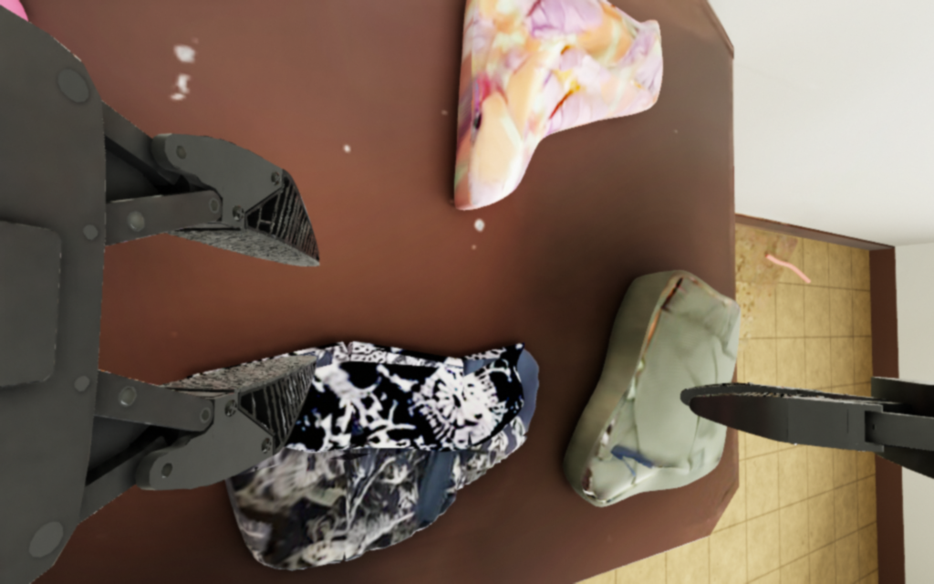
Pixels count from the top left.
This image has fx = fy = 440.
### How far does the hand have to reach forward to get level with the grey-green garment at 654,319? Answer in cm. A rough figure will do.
32 cm

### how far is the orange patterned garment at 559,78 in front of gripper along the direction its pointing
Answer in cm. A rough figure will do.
24 cm

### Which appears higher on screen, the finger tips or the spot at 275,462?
The finger tips

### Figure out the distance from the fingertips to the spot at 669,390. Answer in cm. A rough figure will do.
42 cm

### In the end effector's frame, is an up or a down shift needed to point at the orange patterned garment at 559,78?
Up

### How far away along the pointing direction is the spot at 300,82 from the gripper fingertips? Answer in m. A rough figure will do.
0.16 m

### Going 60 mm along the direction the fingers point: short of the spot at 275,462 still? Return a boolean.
True

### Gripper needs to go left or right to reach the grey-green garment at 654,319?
Right

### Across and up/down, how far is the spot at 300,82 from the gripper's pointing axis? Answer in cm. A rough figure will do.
9 cm to the left; 20 cm up

